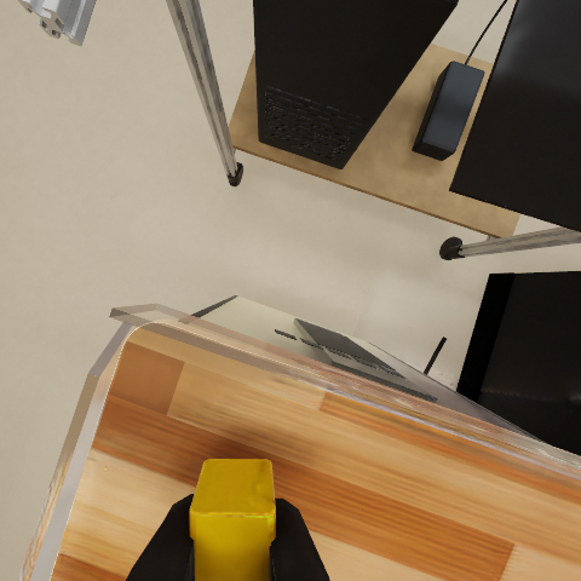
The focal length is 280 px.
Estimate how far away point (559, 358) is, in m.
0.472
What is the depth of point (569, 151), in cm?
9.6
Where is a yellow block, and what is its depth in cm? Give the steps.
Pixel: (240, 492)
Endpoints: (190, 519), (275, 519)
Size in the image = 275 - 190 = 85 px
True size: about 2.8 cm
Distance = focal length * true size / size in the image = 280 * 2.8 / 85 = 9.2 cm
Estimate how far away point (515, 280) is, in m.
0.595
